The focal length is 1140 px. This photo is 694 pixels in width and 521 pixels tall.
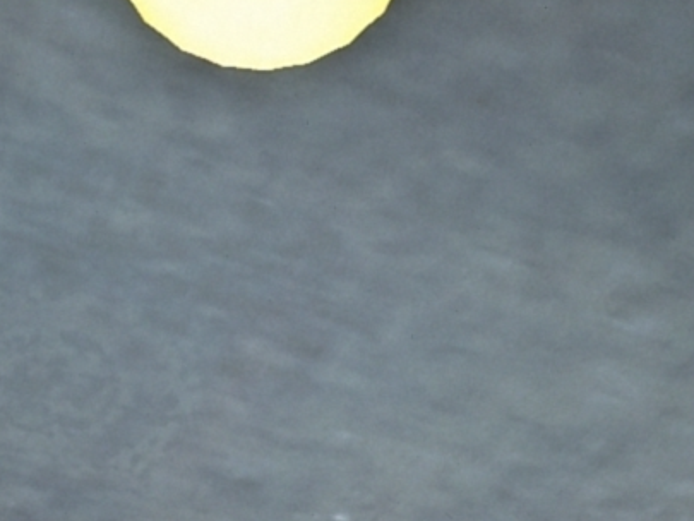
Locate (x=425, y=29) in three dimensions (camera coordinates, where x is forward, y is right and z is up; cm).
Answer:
(19.2, 1.3, 3.9)

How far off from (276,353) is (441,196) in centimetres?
5.3

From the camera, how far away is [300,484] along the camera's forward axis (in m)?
0.271

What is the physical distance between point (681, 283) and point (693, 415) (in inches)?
1.63

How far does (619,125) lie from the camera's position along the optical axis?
207 mm

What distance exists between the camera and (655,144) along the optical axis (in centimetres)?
21.0

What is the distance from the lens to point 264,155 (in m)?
0.208

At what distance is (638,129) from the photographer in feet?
0.682

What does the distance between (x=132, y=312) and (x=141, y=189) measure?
0.032 metres

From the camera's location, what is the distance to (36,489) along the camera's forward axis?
0.269 m

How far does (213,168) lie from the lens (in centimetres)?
20.9

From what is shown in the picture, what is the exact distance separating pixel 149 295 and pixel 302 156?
0.046 metres

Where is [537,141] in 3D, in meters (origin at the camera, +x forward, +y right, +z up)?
(0.208, 0.034, 0.021)

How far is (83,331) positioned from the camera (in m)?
0.235

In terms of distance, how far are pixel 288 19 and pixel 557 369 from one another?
0.112m

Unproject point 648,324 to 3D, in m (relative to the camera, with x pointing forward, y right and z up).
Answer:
(0.240, 0.062, -0.013)

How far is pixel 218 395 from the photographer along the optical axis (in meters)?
0.250

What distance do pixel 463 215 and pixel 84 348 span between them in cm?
8.4

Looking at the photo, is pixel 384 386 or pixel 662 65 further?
pixel 384 386
